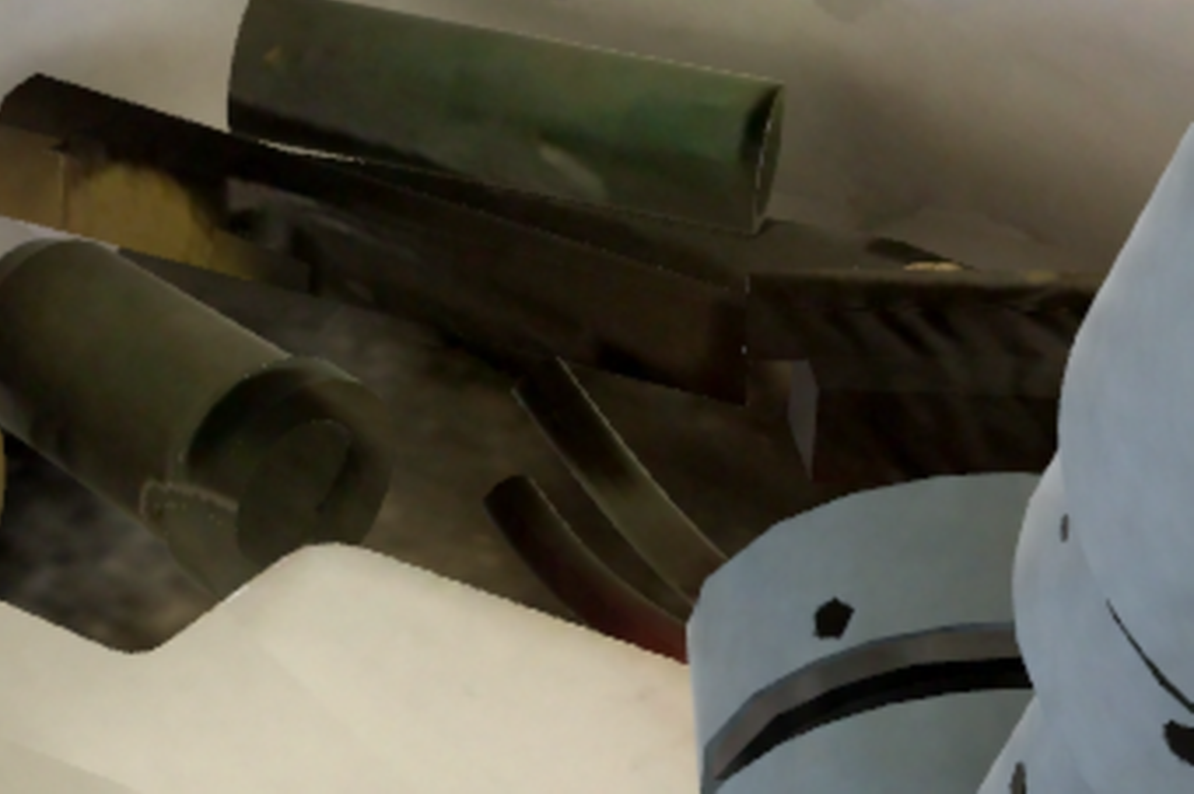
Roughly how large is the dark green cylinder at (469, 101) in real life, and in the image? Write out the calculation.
Real size ≈ 12.8 cm
Endpoints: (231, 57), (776, 159)
Size in pixels = √((776 − 231)² + (159 − 57)²) = 554 px
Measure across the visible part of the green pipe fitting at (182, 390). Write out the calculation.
Real size ≈ 4.8 cm
Endpoints: (108, 503), (230, 320)
Size in pixels = √((230 − 108)² + (503 − 320)²) = 220 px
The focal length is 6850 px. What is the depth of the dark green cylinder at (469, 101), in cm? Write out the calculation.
Distance = focal length × real size ÷ size in pixels = 6850 × 12.8 ÷ 554 = 158.3 cm
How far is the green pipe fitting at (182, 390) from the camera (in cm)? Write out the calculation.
Distance = focal length × real size ÷ size in pixels = 6850 × 4.8 ÷ 220 = 149.5 cm
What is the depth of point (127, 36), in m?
1.584
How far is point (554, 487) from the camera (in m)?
1.516
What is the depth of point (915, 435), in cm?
150.1
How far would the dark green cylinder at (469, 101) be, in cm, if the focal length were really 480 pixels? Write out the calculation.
Distance = focal length × real size ÷ size in pixels = 480 × 12.8 ÷ 554 = 11.1 cm
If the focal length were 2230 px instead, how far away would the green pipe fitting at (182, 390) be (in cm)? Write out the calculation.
Distance = focal length × real size ÷ size in pixels = 2230 × 4.8 ÷ 220 = 48.7 cm
